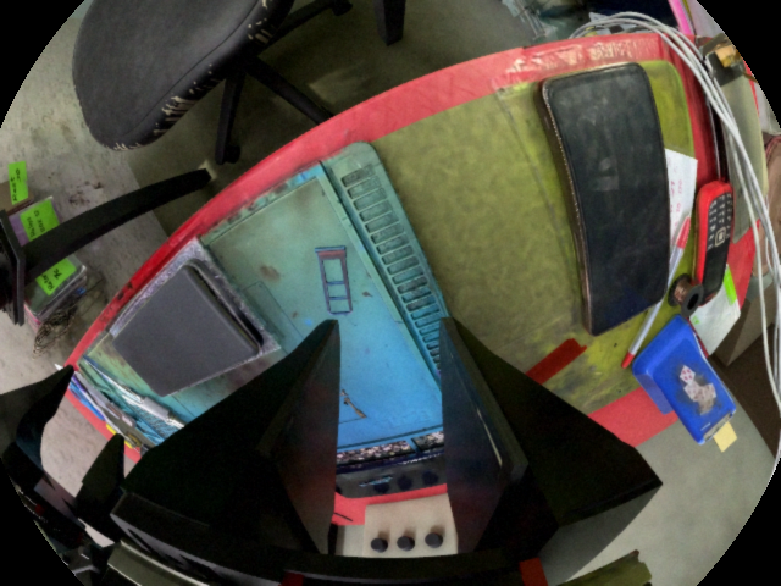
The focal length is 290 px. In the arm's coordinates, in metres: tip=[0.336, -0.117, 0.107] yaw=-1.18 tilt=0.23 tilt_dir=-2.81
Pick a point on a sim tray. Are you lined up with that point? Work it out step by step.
Sim tray: pixel (330, 253)
Going straight down, the gripper lands at: (392, 277)
Offset right in the image ≈ -0.033 m
Offset up in the image ≈ 0.014 m
Image right, in the arm's axes = (cos(yaw), sin(yaw)) = (cos(-1.18), sin(-1.18)) = (0.381, -0.925)
Image up, in the arm's axes = (-sin(yaw), cos(yaw)) = (0.925, 0.381)
Move = offset right · image right + offset up · image up = -0.033 · (0.381, -0.925) + 0.014 · (0.925, 0.381) = (0.000, 0.036) m
New position = tip + move = (0.336, -0.117) + (0.000, 0.036) = (0.336, -0.081) m
Length of the move = √(0.000² + 0.036²) = 0.036 m
Lined up (within 0.02 m)? 0.036 ≥ 0.02, so no
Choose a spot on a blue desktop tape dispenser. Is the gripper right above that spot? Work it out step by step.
Blue desktop tape dispenser: pixel (676, 379)
Going straight down, the gripper lands at: (392, 277)
Offset right in the image ≈ 0.236 m
Offset up in the image ≈ -0.068 m
Image right, in the arm's axes = (cos(yaw), sin(yaw)) = (cos(-1.18), sin(-1.18)) = (0.381, -0.925)
Image up, in the arm's axes = (-sin(yaw), cos(yaw)) = (0.925, 0.381)
Move = offset right · image right + offset up · image up = 0.236 · (0.381, -0.925) + (-0.068) · (0.925, 0.381) = (0.027, -0.244) m
New position = tip + move = (0.336, -0.117) + (0.027, -0.244) = (0.363, -0.361) m
Length of the move = √(0.027² + (-0.244)²) = 0.245 m
Lined up (within 0.02 m)? 0.245 ≥ 0.02, so no
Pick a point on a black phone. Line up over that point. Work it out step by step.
Black phone: pixel (624, 248)
Going straight down, the gripper lands at: (392, 277)
Offset right in the image ≈ 0.136 m
Offset up in the image ≈ 0.026 m
Image right, in the arm's axes = (cos(yaw), sin(yaw)) = (cos(-1.18), sin(-1.18)) = (0.381, -0.925)
Image up, in the arm's axes = (-sin(yaw), cos(yaw)) = (0.925, 0.381)
Move = offset right · image right + offset up · image up = 0.136 · (0.381, -0.925) + 0.026 · (0.925, 0.381) = (0.076, -0.116) m
New position = tip + move = (0.336, -0.117) + (0.076, -0.116) = (0.412, -0.233) m
Length of the move = √(0.076² + (-0.116)²) = 0.139 m
Already lined up (within 0.02 m)? 0.139 ≥ 0.02, so no
